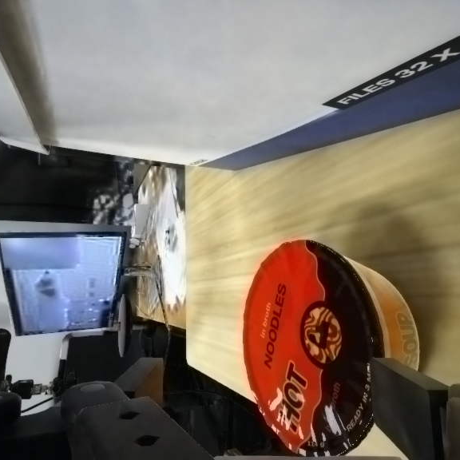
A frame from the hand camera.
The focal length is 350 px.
<question>My fingers vs the instant noodle container near (305, 367): how far apart, left to right?</question>
<answer>Right 38 mm</answer>
<question>The instant noodle container near (305, 367) — how far ahead of the fingertips along the approach axis?</question>
<answer>Roughly 116 mm</answer>
<question>in gripper frame, up/down to the spot at pixel (244, 275)?</question>
<answer>Up 41 mm</answer>
